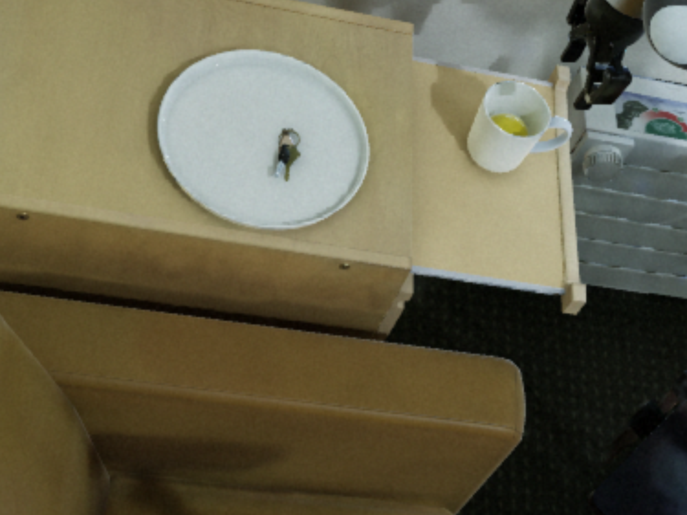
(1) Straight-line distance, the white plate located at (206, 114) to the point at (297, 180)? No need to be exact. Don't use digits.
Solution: Fourteen centimetres
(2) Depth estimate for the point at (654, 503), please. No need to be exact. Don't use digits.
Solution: One hundred forty-nine centimetres
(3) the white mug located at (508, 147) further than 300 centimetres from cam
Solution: No
